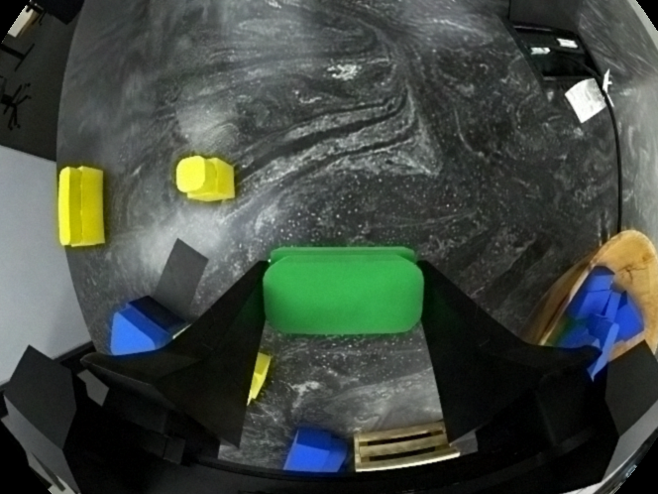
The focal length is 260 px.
> 9 cm — is the socket lid located at (525,7) closer than that to the camera?
No.
> 40 cm — is the point at (348,152) closer than that to the camera?
Yes.
> 3.9 cm — is the green block located at (364,278) closer than that to the camera?
No.
> 10 cm — is the small yellow block located at (219,176) closer than that to the camera?
No.
> 4 cm — is the point at (261,308) closer than that to the camera?
No.
